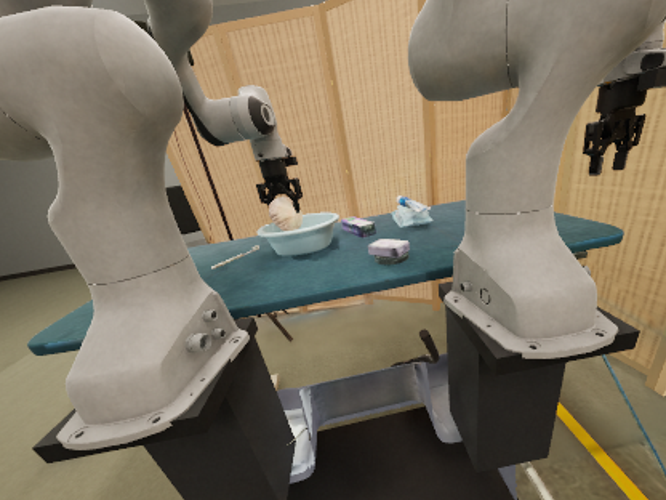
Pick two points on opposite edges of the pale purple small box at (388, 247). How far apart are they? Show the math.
Real span ≈ 9.9 cm
Edges: (368, 246), (408, 249)
Span in pixels = √((408 − 368)² + (249 − 246)²) = 40 px
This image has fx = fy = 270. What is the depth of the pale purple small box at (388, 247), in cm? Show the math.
Depth = focal length × real span ÷ span in pixels = 270 × 9.9 ÷ 40 = 66.8 cm
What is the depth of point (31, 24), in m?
0.22
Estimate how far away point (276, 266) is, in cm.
77.8
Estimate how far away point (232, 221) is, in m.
1.80
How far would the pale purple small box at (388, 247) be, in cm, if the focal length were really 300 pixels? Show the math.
Depth = focal length × real span ÷ span in pixels = 300 × 9.9 ÷ 40 = 74.2 cm
